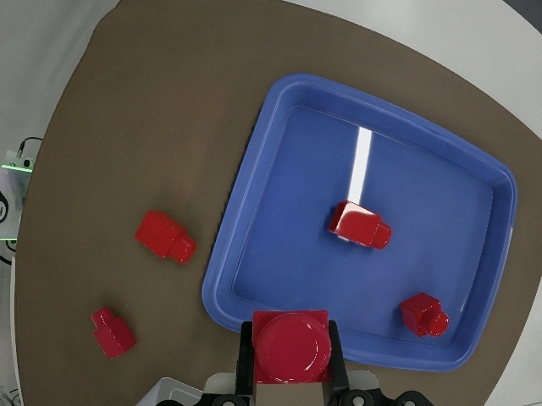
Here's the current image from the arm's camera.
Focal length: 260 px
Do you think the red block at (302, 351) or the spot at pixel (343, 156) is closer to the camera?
the red block at (302, 351)
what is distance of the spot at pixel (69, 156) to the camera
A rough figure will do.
28 centimetres
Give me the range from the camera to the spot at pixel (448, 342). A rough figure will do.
25 centimetres
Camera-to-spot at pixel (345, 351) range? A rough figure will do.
23 centimetres
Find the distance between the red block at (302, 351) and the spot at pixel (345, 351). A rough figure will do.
19 centimetres
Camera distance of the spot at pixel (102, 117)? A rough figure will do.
28 centimetres
